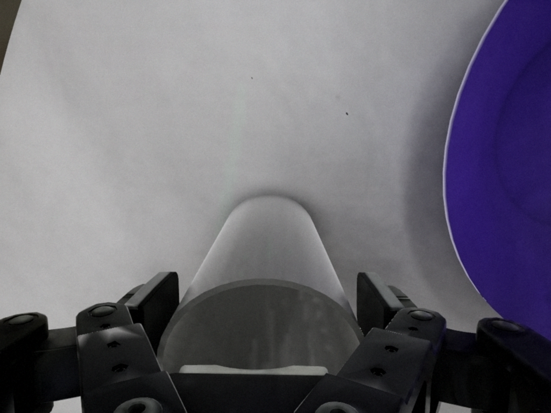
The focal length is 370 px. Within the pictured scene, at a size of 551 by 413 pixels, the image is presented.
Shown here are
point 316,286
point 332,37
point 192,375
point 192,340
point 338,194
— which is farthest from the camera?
point 338,194

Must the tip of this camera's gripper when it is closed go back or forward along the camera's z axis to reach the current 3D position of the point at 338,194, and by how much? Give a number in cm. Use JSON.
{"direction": "forward", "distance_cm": 5.1}

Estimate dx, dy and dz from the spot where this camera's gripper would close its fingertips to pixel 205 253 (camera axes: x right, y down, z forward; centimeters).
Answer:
(-3.7, -0.8, 6.3)

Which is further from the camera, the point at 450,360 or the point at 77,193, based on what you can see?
the point at 77,193

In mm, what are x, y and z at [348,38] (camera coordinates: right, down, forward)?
(35, -80, 176)

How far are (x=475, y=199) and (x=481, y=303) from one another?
8.6cm

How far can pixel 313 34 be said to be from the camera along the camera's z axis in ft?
0.57

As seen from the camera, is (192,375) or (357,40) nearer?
(192,375)

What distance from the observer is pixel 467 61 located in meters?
0.18

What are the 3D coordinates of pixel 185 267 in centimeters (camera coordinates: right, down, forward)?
(-5.2, 3.6, 21.6)

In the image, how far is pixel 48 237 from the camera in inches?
8.28

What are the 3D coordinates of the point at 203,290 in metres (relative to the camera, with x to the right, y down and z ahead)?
(-0.021, 0.024, 0.107)

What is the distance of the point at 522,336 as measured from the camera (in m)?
0.08

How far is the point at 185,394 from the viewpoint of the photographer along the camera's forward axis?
0.07 metres

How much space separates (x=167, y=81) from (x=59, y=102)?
0.184 feet

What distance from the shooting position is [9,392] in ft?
0.27

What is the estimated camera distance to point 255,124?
189mm

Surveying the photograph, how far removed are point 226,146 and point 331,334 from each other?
0.10 metres

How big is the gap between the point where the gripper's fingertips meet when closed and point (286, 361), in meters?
0.03

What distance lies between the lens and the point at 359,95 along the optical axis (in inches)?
7.25

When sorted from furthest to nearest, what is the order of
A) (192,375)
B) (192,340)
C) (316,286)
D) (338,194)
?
(338,194) → (192,340) → (316,286) → (192,375)

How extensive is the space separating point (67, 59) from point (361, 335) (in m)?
0.18

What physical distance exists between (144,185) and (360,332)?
0.462ft

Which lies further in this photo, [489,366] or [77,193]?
[77,193]

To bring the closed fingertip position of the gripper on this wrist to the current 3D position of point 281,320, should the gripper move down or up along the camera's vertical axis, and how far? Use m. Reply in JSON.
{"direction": "down", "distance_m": 0.021}

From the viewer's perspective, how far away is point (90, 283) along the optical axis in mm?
220

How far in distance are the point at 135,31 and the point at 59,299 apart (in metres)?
0.16
